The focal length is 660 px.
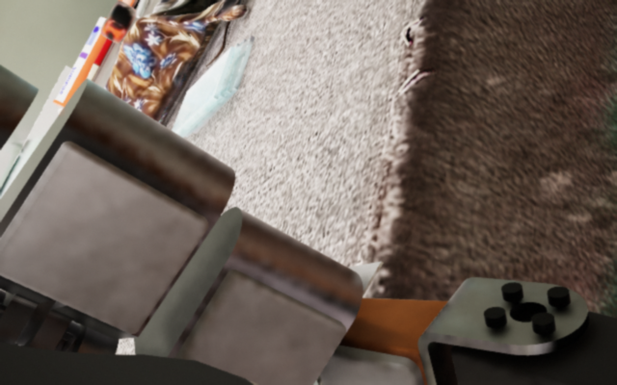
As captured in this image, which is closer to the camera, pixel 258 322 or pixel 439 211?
pixel 258 322

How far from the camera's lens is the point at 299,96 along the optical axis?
1.029ft

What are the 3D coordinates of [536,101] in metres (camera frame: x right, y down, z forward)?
(0.090, -0.036, 0.261)

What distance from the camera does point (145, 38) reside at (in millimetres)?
530

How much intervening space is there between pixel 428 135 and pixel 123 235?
137 millimetres

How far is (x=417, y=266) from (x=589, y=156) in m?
0.117

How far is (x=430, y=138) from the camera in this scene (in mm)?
219

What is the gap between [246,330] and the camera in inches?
4.52

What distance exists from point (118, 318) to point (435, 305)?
6.5cm

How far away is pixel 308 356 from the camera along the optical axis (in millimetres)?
121

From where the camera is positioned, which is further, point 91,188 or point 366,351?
point 366,351

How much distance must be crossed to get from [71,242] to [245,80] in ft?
1.040

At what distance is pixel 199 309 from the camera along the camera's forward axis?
0.372ft

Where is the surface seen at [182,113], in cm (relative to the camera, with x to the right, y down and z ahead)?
(-8.7, -5.5, 45.3)

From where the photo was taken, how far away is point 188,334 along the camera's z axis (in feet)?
0.373

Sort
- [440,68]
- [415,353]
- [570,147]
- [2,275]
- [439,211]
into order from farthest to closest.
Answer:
[570,147] → [440,68] → [439,211] → [415,353] → [2,275]

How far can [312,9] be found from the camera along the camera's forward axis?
0.360 meters
